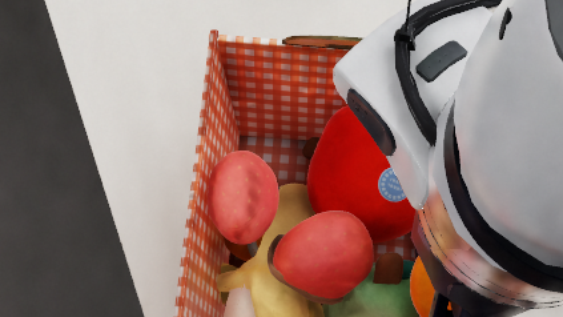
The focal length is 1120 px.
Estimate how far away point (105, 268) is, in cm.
146.3
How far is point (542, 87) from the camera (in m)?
0.288
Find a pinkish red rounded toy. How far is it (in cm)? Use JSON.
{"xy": [340, 243], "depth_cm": 60.8}
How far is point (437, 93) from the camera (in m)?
0.423
